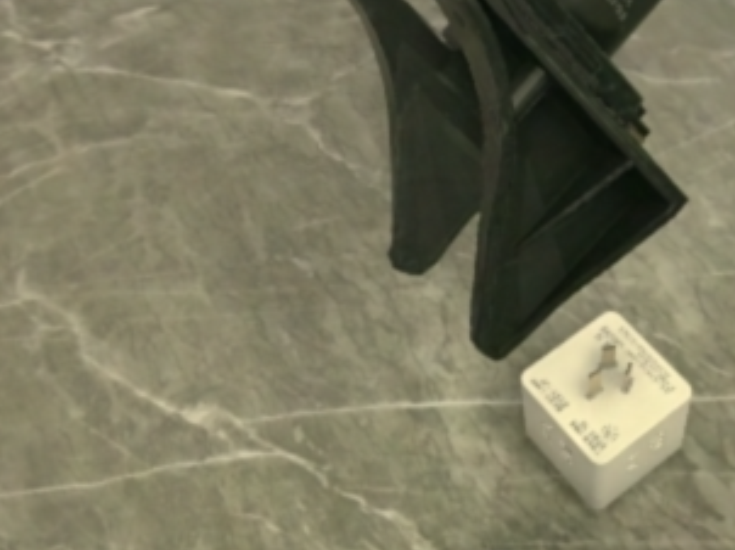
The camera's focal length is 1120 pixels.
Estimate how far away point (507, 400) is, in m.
0.59
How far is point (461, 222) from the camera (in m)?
0.45
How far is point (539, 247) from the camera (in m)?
0.36
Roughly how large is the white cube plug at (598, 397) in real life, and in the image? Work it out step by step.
Actual span ≈ 7.9 cm
Endpoints: (557, 345), (654, 467)
Span in pixels = √((654 - 557)² + (467 - 345)²) = 156 px
